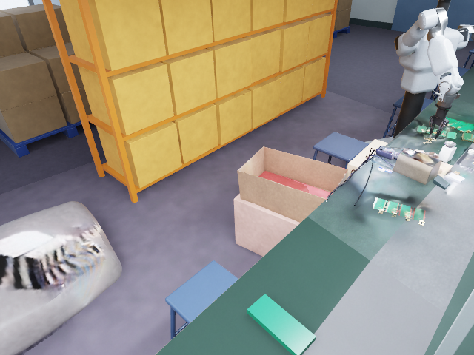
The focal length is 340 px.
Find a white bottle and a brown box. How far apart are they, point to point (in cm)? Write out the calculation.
White bottle: pixel (444, 154), depth ≈ 168.4 cm
Brown box: pixel (409, 160), depth ≈ 156.6 cm
Difference across the image ≈ 23.0 cm
Depth difference = 168.4 - 156.6 = 11.8 cm
Total distance = √(difference across the image² + depth difference²) = √(23.0² + 11.8²) = 25.9 cm
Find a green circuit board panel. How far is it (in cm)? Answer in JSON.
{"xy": [421, 215], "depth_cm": 138.8}
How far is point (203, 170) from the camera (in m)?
3.014
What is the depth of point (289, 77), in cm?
356.2
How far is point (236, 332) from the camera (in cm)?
100.4
